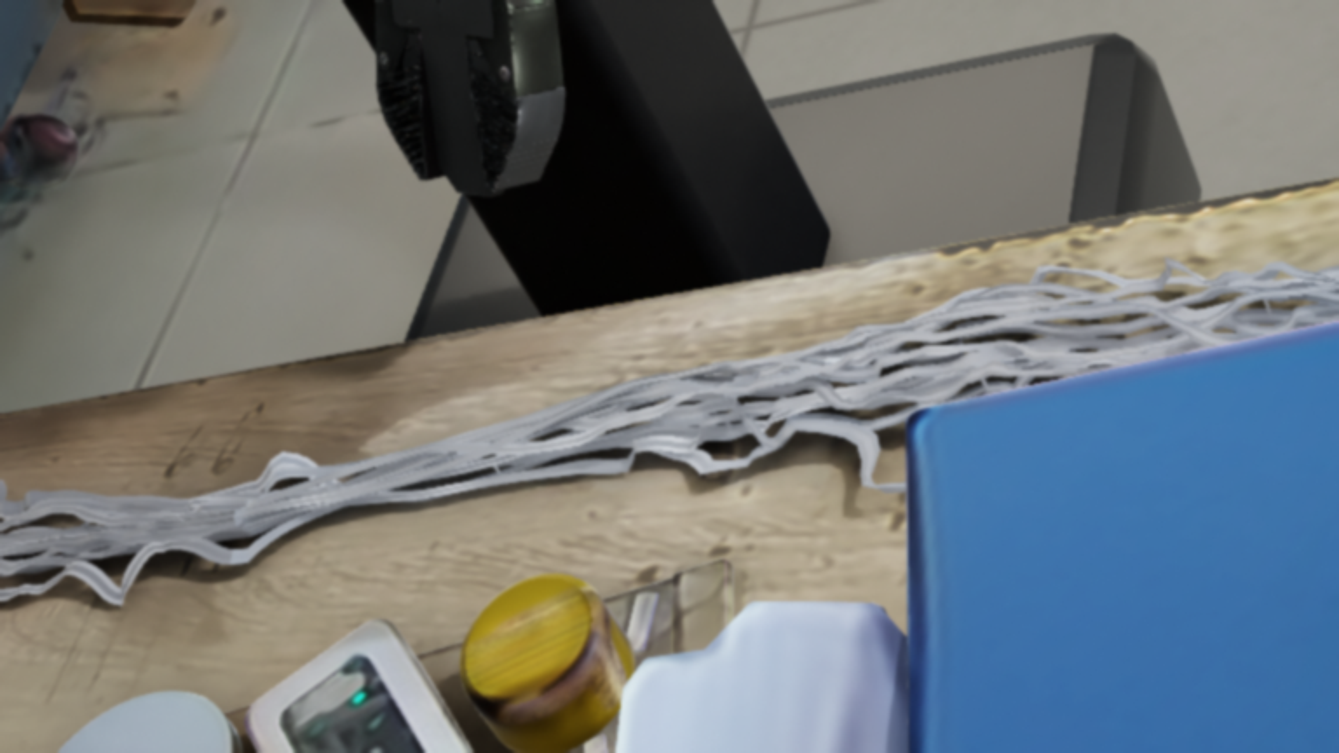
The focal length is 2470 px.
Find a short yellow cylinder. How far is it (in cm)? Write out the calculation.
Pixel: (557, 642)
Edges: (478, 712), (614, 617)
Span in the image = √((614 - 478)² + (712 - 617)²) = 166 px
Actual span ≈ 5.3 cm
Depth = focal length · actual span / span in the image = 2470 · 5.3 / 166 = 78.9 cm
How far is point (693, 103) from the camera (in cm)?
155.8
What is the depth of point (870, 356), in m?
0.857
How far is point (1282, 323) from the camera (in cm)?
78.2
